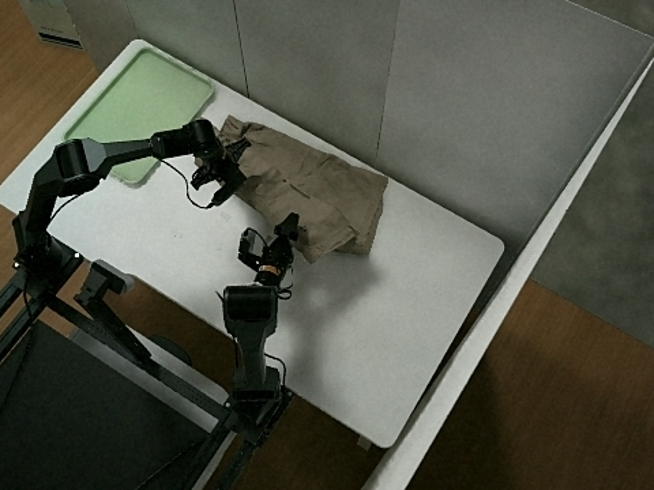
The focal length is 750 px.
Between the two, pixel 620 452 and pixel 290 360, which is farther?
pixel 620 452

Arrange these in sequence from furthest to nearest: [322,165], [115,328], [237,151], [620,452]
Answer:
[620,452] → [322,165] → [237,151] → [115,328]

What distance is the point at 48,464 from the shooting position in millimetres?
1681

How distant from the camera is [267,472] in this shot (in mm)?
2356

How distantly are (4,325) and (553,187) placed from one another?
184.0 cm

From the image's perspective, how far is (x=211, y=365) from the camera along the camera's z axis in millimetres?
2479

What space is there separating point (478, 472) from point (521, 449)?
0.16 m

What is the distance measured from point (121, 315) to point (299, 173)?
953mm

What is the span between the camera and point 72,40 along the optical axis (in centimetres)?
287.2

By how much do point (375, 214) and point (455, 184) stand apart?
0.711ft

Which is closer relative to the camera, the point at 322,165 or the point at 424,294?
the point at 424,294

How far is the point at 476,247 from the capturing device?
6.176 feet

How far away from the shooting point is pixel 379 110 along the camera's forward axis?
1751 millimetres

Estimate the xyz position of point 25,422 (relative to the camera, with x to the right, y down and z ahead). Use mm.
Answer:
(-674, 397, 1714)

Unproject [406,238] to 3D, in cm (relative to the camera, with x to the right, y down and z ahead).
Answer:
(20.2, -1.6, 189.0)

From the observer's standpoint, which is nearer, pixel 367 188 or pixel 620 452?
pixel 367 188

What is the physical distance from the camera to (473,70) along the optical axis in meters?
1.45

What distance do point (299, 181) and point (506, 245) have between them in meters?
0.59

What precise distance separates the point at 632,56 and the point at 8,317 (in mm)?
2122

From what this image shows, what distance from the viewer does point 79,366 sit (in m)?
1.76

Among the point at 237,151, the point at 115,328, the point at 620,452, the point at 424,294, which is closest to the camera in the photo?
the point at 115,328

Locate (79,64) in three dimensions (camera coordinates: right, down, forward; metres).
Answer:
(-0.957, -0.699, 2.908)

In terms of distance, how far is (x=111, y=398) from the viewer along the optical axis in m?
1.73
